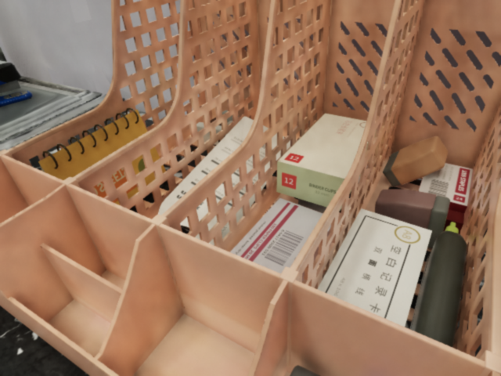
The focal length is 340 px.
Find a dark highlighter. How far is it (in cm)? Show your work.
Position in the image: (435, 319)
Edges: (422, 279), (462, 286)
Size in pixels = sqrt((462 - 422)^2 + (286 - 279)^2) = 41 px
Real size ≈ 2.4 cm
Depth = focal length * real size / size in pixels = 340 * 2.4 / 41 = 19.9 cm
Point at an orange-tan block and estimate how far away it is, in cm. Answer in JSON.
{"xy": [424, 151], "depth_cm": 31.2}
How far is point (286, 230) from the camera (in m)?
0.265
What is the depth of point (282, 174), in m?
0.285
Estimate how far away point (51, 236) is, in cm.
22.5
